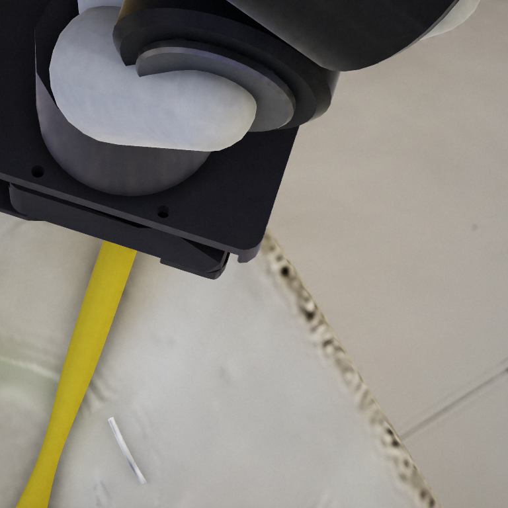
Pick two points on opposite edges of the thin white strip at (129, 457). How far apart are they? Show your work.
Physical size ≈ 2.7 cm
Edge pixels: (109, 418), (143, 484)
Size in the image = √((143 - 109)² + (484 - 418)²) = 74 px
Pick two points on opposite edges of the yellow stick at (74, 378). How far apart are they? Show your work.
Physical size ≈ 1.1 cm
Edge pixels: (60, 373), (89, 383)
Size in the image = √((89 - 60)² + (383 - 373)²) = 31 px
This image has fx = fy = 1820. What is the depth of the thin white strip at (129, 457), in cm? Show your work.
Distance from the camera = focal length · physical size / size in the image = 1820 · 2.7 / 74 = 66.4 cm
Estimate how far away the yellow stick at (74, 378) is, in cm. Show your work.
Distance from the camera = focal length · physical size / size in the image = 1820 · 1.1 / 31 = 64.6 cm
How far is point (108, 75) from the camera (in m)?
0.475
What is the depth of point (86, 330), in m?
0.650
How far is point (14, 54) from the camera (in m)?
0.564
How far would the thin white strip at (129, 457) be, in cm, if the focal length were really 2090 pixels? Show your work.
Distance from the camera = focal length · physical size / size in the image = 2090 · 2.7 / 74 = 76.3 cm
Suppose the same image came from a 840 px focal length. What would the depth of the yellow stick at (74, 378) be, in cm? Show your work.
Distance from the camera = focal length · physical size / size in the image = 840 · 1.1 / 31 = 29.8 cm
